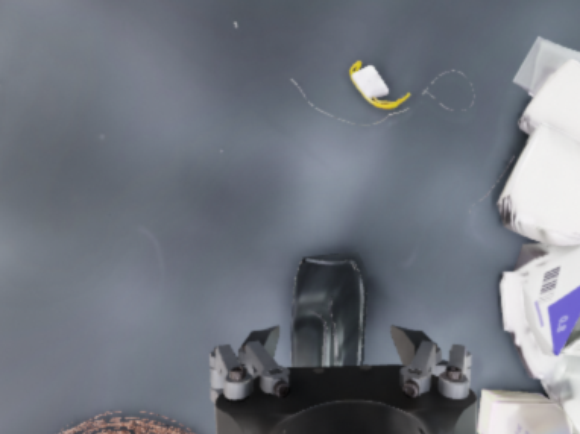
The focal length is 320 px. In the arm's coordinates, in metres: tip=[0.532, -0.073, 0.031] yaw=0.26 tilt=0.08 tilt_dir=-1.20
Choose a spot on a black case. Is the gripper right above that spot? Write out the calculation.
Black case: pixel (325, 331)
Where the gripper would land: (334, 319)
Gap right in the picture ≈ -0.006 m
Gap up in the picture ≈ -0.009 m
Picture right, in the arm's axes = (cos(yaw), sin(yaw)) = (cos(0.26), sin(0.26)) = (0.966, 0.257)
Picture up, in the arm's axes = (-sin(yaw), cos(yaw)) = (-0.257, 0.966)
Move = gap right · picture right + gap up · picture up = -0.006 · (0.966, 0.257) + (-0.009) · (-0.257, 0.966) = (-0.003, -0.010) m
Target = tip + move = (0.532, -0.073) + (-0.003, -0.010) = (0.529, -0.083) m
Distance to move = √((-0.003)² + (-0.010)²) = 0.010 m
Lined up (within 0.02 m)? 0.010 < 0.02, so yes
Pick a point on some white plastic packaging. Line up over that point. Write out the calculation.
White plastic packaging: pixel (524, 348)
Where the gripper would land: (334, 319)
Gap right in the picture ≈ 0.157 m
Gap up in the picture ≈ -0.029 m
Picture right, in the arm's axes = (cos(yaw), sin(yaw)) = (cos(0.26), sin(0.26)) = (0.966, 0.257)
Picture up, in the arm's axes = (-sin(yaw), cos(yaw)) = (-0.257, 0.966)
Move = gap right · picture right + gap up · picture up = 0.157 · (0.966, 0.257) + (-0.029) · (-0.257, 0.966) = (0.159, 0.012) m
Target = tip + move = (0.532, -0.073) + (0.159, 0.012) = (0.691, -0.061) m
Distance to move = √(0.159² + 0.012²) = 0.159 m
Lined up before the move (within 0.02 m)? 0.159 ≥ 0.02, so no
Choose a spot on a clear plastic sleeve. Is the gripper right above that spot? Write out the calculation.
Clear plastic sleeve: pixel (539, 73)
Where the gripper would land: (334, 319)
Gap right in the picture ≈ 0.152 m
Gap up in the picture ≈ 0.184 m
Picture right, in the arm's axes = (cos(yaw), sin(yaw)) = (cos(0.26), sin(0.26)) = (0.966, 0.257)
Picture up, in the arm's axes = (-sin(yaw), cos(yaw)) = (-0.257, 0.966)
Move = gap right · picture right + gap up · picture up = 0.152 · (0.966, 0.257) + 0.184 · (-0.257, 0.966) = (0.100, 0.217) m
Target = tip + move = (0.532, -0.073) + (0.100, 0.217) = (0.632, 0.144) m
Distance to move = √(0.100² + 0.217²) = 0.239 m
Lined up (within 0.02 m)? 0.239 ≥ 0.02, so no
